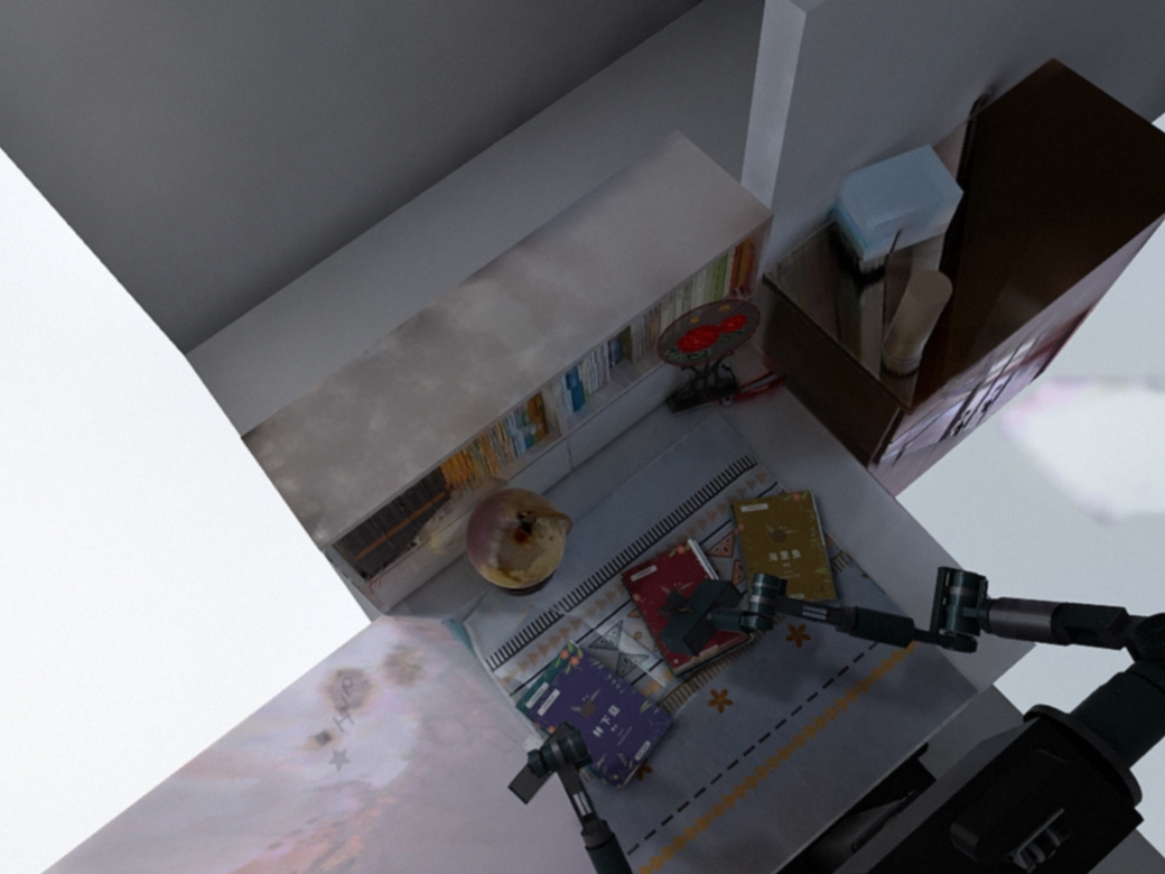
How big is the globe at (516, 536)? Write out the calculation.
True size ≈ 19.0 cm
Edge pixels: (488, 579), (543, 496)
Size in pixels = √((543 − 488)² + (579 − 496)²) = 100 px
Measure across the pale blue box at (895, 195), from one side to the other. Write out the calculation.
True size ≈ 18.1 cm
Edge pixels: (882, 161), (913, 244)
Size in pixels = √((913 − 882)² + (244 − 161)²) = 89 px
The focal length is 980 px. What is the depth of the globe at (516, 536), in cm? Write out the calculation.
Distance = focal length × true size / size in pixels = 980 × 19.0 / 100 = 186.2 cm
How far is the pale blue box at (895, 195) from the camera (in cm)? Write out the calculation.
Distance = focal length × true size / size in pixels = 980 × 18.1 / 89 = 199.3 cm
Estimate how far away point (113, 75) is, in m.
2.380
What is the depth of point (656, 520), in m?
2.079
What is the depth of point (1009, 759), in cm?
126.7
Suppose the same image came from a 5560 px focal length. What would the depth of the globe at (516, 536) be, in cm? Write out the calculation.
Distance = focal length × true size / size in pixels = 5560 × 19.0 / 100 = 1056.4 cm
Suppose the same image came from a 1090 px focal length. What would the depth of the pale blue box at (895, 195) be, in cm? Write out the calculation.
Distance = focal length × true size / size in pixels = 1090 × 18.1 / 89 = 221.7 cm
